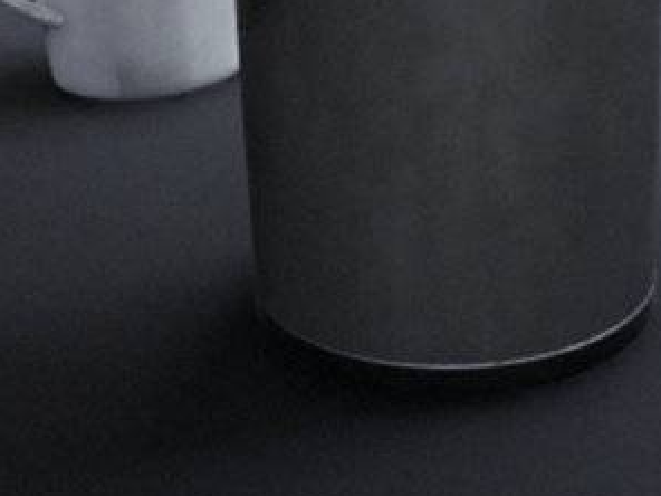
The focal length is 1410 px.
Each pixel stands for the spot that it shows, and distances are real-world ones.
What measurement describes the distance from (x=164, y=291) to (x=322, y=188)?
0.079 metres

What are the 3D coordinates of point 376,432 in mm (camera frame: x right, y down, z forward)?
(10, 38, 293)

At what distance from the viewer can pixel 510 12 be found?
0.270 m

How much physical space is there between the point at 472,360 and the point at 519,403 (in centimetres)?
1.4

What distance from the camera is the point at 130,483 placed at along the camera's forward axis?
0.281 metres

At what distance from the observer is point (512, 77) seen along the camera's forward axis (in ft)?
0.901

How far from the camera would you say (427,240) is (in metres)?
0.289

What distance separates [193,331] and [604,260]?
0.100 m

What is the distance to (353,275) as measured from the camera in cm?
29.8

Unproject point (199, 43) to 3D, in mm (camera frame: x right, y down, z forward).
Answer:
(-45, -71, 492)

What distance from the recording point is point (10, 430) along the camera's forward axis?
0.302 metres

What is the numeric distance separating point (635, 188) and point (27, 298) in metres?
0.155

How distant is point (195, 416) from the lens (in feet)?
0.993

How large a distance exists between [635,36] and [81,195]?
191 millimetres

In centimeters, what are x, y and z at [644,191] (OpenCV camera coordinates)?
(6.9, -1.3, 30.7)

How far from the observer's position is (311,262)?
0.304 meters

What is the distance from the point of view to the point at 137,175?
43.1 centimetres

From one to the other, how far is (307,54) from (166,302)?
94mm
